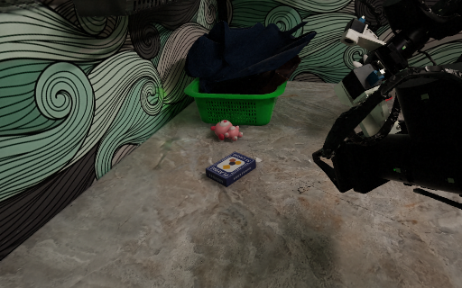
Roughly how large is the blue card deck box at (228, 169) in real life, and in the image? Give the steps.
Actual size ≈ 9.6 cm
Edge pixels: (212, 179), (250, 157)
Apparent size = sqrt((250 - 212)^2 + (179 - 157)^2) = 44 px
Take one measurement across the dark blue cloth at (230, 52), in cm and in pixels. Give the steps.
Actual size ≈ 30.4 cm
Edge pixels: (185, 67), (294, 32)
Apparent size = sqrt((294 - 185)^2 + (67 - 32)^2) = 114 px
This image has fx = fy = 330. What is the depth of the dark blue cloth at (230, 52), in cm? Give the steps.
Depth = focal length * actual size / apparent size = 330 * 30.4 / 114 = 88.0 cm
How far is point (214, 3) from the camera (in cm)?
119.9
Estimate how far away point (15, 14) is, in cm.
53.4
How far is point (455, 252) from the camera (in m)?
0.47
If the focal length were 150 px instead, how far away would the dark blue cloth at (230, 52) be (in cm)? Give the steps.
Depth = focal length * actual size / apparent size = 150 * 30.4 / 114 = 40.0 cm
